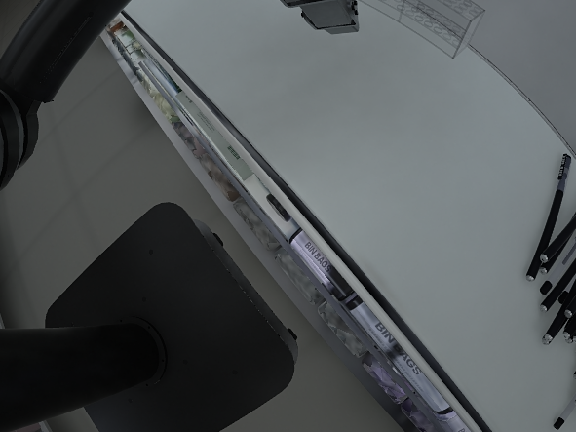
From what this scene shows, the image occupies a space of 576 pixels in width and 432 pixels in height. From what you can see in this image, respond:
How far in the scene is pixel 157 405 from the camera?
589 millimetres

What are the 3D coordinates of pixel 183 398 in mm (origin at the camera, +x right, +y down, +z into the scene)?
(-252, 442, 593)

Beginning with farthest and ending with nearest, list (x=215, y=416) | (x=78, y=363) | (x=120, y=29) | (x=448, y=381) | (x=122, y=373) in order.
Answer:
(x=120, y=29) → (x=215, y=416) → (x=122, y=373) → (x=78, y=363) → (x=448, y=381)

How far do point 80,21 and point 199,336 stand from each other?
659 mm

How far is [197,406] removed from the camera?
0.586 meters

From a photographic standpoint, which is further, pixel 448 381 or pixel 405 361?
pixel 405 361

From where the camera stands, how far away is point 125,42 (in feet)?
3.780

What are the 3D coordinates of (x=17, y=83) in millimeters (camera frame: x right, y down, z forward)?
(-153, -76, 105)

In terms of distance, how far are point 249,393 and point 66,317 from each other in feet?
1.908

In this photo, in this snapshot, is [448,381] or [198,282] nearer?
[448,381]

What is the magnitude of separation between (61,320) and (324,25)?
0.961m

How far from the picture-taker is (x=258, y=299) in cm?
81.6

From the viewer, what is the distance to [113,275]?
689mm

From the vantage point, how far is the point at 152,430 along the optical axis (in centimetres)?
56.9

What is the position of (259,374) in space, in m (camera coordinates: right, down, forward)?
(-0.063, 0.358, 0.600)

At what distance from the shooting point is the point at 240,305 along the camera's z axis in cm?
64.6

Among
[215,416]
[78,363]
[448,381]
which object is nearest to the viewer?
[448,381]

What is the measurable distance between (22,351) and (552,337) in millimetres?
597

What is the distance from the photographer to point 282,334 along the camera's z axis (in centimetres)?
78.4

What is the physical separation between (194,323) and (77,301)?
387 millimetres

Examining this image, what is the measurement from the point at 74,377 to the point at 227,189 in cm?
67.0

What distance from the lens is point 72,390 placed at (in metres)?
0.318

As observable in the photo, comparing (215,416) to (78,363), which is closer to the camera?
(78,363)
